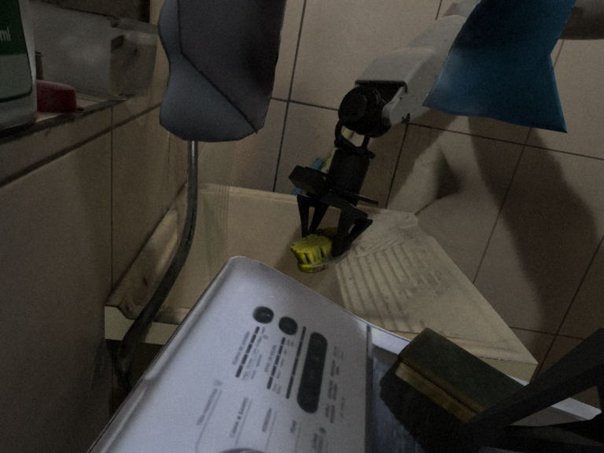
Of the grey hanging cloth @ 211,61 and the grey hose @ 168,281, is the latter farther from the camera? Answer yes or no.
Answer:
Yes
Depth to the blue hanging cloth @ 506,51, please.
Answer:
Approximately 25.9cm
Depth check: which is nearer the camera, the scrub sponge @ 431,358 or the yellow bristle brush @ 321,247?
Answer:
The scrub sponge
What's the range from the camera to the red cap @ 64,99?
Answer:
Approximately 37.7cm
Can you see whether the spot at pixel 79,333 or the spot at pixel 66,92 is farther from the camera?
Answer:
The spot at pixel 79,333
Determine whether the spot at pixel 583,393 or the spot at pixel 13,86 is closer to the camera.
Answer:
The spot at pixel 13,86
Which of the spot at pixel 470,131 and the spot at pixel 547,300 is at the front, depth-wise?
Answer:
The spot at pixel 470,131
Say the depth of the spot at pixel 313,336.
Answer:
Approximately 41.1cm
